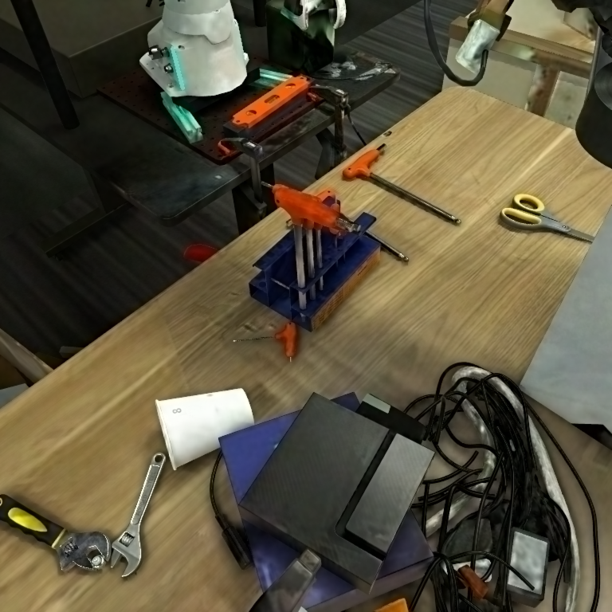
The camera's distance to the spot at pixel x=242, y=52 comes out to 106.3cm.
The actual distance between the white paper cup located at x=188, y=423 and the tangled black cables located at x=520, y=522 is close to 40.0cm.
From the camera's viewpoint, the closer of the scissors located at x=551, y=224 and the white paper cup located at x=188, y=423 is the white paper cup.
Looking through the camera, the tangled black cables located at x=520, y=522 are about 63.5cm away.
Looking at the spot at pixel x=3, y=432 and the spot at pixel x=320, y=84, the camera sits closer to the spot at pixel x=3, y=432.
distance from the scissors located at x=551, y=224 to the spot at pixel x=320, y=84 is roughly 52.0cm
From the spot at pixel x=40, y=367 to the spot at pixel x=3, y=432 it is 34.4cm.
